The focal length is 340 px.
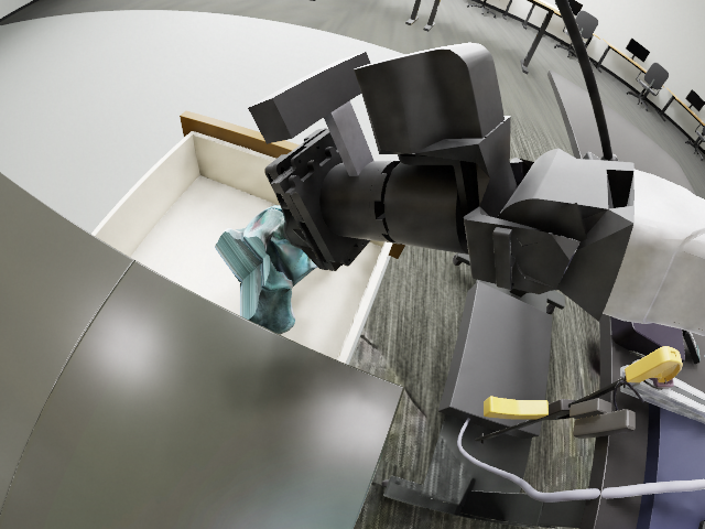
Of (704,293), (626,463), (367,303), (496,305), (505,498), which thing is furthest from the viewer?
(496,305)

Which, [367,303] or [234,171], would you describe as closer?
[367,303]

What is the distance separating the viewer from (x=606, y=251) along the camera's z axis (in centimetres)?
11.1

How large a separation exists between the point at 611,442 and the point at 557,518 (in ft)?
1.54

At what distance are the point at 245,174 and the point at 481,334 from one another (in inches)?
34.61

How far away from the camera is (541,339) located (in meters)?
1.07

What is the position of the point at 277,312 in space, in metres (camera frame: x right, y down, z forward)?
(-0.084, 0.054, 0.368)

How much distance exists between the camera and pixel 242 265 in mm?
365

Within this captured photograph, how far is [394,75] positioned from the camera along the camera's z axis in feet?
0.45

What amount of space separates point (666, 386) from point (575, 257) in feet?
0.80

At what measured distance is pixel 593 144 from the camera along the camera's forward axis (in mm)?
528

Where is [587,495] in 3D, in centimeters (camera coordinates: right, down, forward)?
(20.7, 20.3, 19.5)

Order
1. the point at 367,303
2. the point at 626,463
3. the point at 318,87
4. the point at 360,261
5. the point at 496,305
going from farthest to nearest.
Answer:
the point at 496,305 → the point at 360,261 → the point at 367,303 → the point at 626,463 → the point at 318,87

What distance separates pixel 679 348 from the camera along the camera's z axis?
0.25 metres

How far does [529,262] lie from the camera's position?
13.6 cm

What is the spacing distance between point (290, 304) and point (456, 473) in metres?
0.86

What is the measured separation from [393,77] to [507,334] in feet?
3.64

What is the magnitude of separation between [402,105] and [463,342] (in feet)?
3.33

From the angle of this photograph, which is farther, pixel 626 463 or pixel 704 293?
pixel 626 463

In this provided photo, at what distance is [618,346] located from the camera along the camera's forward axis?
0.898 ft

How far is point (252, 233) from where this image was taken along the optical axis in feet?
1.14

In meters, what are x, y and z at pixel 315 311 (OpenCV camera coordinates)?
(-0.056, 0.070, 0.501)

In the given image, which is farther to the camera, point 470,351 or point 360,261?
point 470,351
